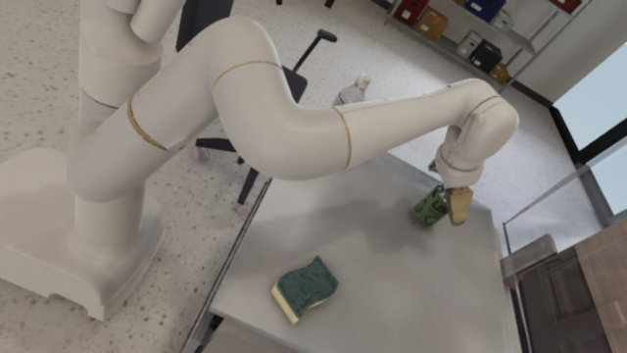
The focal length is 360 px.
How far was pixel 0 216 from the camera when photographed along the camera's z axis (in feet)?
3.337

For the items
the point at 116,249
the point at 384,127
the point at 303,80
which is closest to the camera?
the point at 384,127

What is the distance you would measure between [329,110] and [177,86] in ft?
0.708

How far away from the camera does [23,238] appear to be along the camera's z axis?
1008 millimetres

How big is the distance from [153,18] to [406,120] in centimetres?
43.2

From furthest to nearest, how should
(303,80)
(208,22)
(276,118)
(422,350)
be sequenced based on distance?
(303,80) → (208,22) → (422,350) → (276,118)

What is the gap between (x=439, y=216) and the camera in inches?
32.70

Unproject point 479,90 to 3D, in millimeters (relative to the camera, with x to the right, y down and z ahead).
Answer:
(265, -137, 570)

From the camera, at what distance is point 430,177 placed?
1023mm

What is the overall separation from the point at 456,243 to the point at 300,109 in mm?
634

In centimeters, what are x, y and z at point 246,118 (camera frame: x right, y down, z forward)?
(-7.9, -6.9, 42.1)

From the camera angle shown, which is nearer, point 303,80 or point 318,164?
point 318,164

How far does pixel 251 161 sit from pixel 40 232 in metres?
0.949

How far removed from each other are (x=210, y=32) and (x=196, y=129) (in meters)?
0.148

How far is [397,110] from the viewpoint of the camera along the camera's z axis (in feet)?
1.643

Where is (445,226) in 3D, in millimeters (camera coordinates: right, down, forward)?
(338, 129, 915)

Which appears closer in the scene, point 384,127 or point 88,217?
point 384,127

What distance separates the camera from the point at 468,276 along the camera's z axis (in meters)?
0.840

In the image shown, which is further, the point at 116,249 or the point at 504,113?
the point at 116,249

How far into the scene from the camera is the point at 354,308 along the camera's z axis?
2.155 ft

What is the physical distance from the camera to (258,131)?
0.417 m

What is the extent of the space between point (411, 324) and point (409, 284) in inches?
3.27

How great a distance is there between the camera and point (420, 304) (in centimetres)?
72.8
